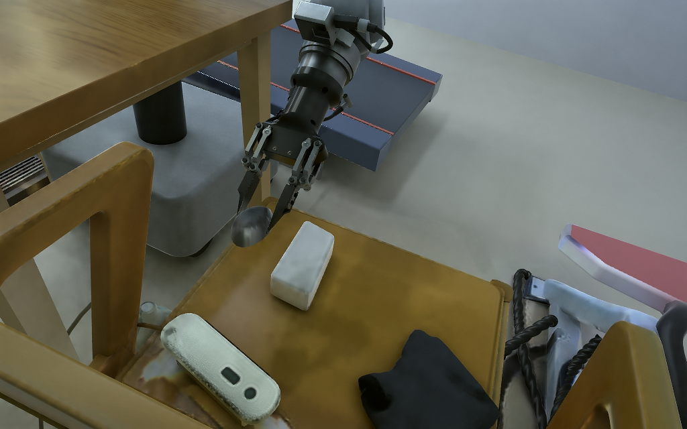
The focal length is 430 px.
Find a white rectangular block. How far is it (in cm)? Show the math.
Pixel: (303, 254)
Edge pixels: (285, 301), (321, 228)
Size in pixels = sqrt((321 - 285)^2 + (301 - 228)^2) = 81 px
Physical size ≈ 13.3 cm
Depth = focal length * physical size / size in pixels = 430 * 13.3 / 81 = 70.6 cm
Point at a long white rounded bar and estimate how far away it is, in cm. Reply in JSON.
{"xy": [244, 399], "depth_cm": 47.5}
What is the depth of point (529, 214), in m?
1.601
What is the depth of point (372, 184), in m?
1.609
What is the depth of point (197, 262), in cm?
122.5
